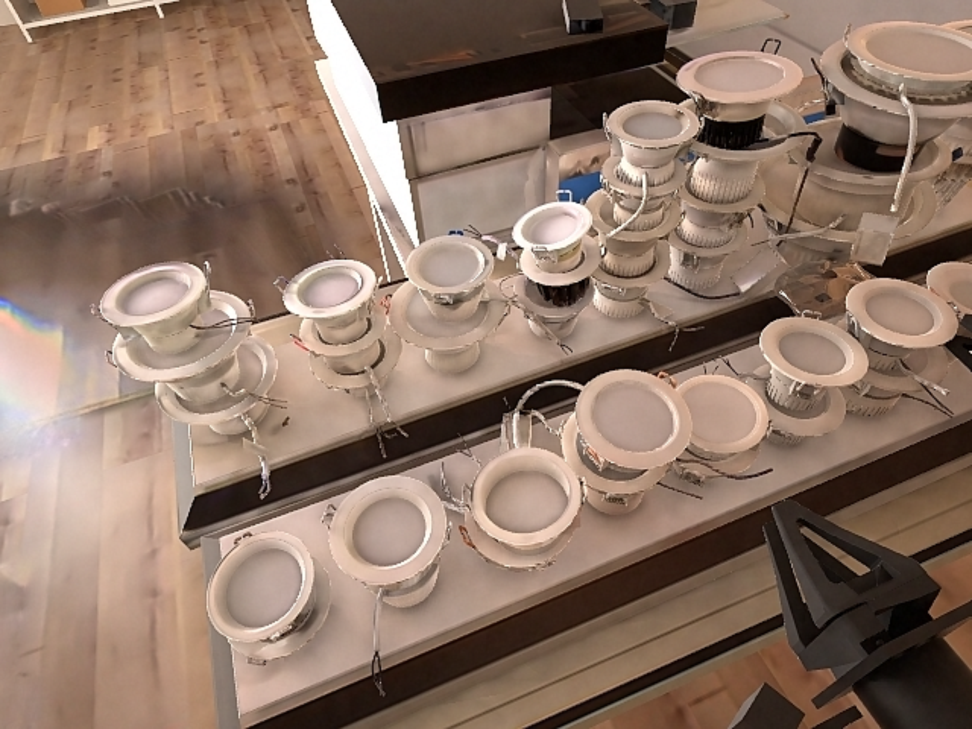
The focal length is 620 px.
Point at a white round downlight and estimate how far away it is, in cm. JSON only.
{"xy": [822, 359], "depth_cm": 57.5}
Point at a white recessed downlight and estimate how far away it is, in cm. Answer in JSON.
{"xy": [883, 318], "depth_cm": 58.6}
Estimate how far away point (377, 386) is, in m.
0.656
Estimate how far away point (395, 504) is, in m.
0.516
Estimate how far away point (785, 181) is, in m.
0.800
